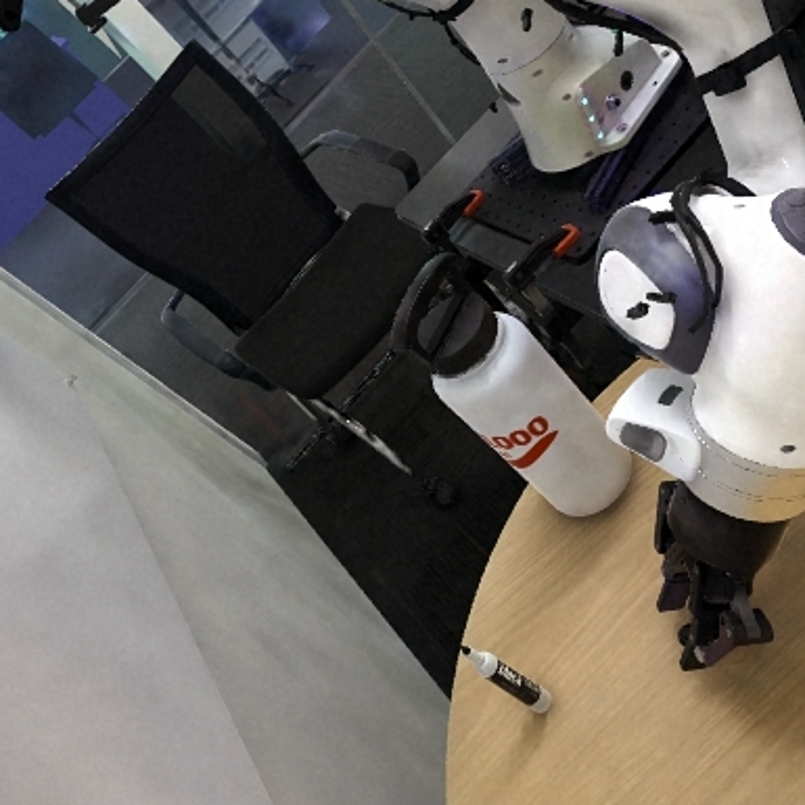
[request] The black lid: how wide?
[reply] around 3.0 inches
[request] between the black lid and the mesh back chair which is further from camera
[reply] the mesh back chair
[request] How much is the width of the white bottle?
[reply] around 3.4 inches
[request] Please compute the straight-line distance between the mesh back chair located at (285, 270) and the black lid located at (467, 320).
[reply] around 59.3 inches
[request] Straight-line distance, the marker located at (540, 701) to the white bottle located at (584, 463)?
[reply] around 7.8 inches
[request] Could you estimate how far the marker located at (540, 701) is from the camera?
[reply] around 27.1 inches
